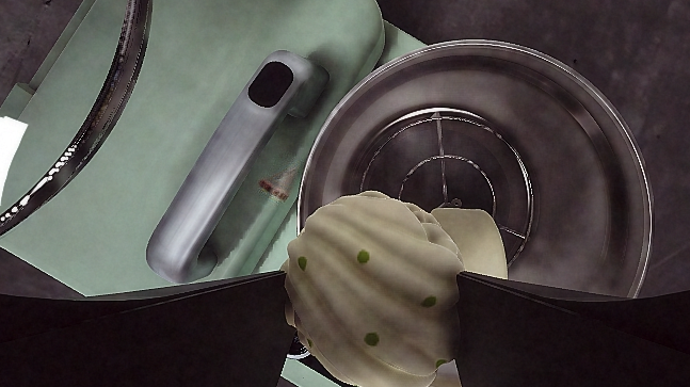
How far sideways must you move the gripper to be aligned with the wire steaming rack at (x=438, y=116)?
A: right 4cm B: left 4cm
A

Does the robot need to move its hand up or down, as its camera sees things, to point at the wire steaming rack?
A: up B: down
A

camera to the wire steaming rack distance pls
A: 28cm B: 18cm
B

